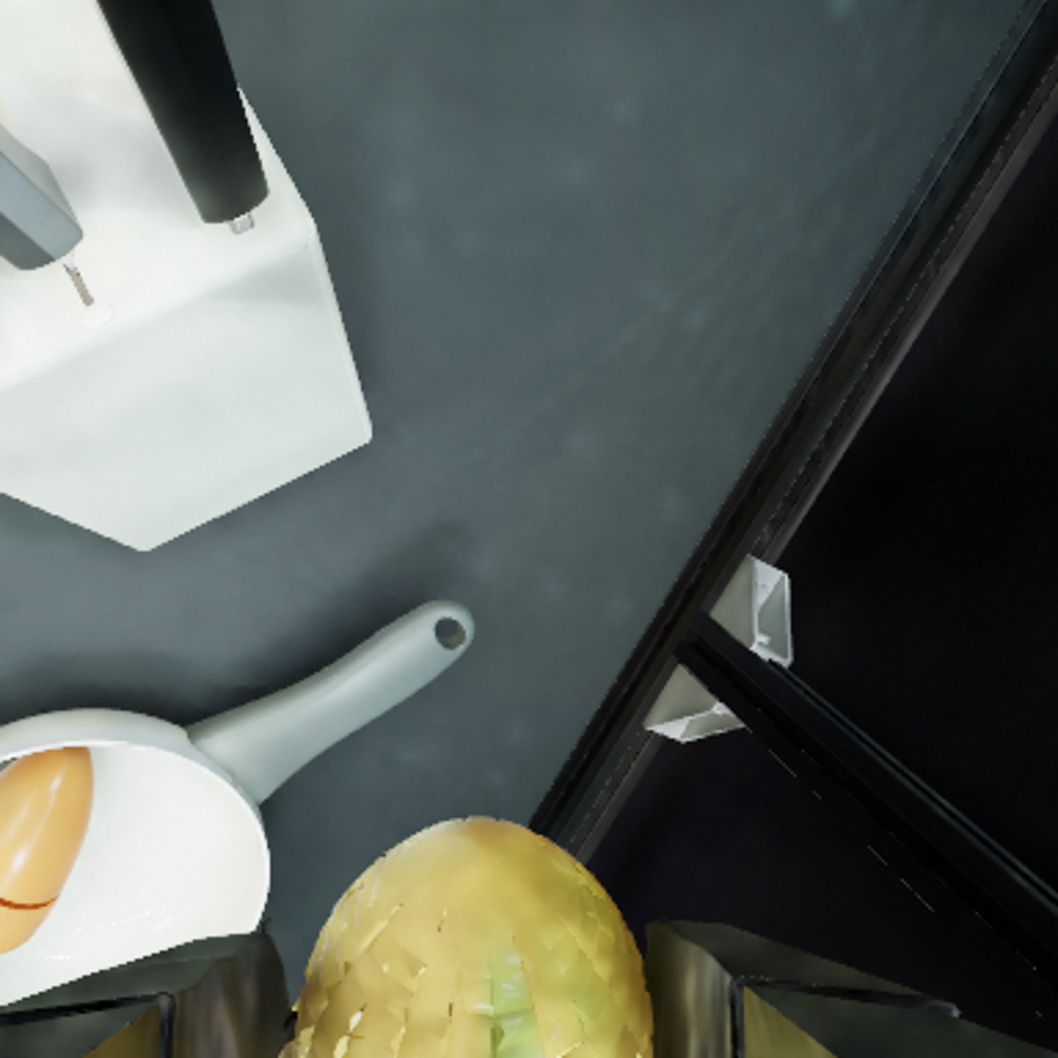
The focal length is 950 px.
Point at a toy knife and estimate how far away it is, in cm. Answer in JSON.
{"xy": [224, 177], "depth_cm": 12.9}
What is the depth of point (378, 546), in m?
0.318
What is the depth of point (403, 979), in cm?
7.7
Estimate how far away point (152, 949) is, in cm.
33.6
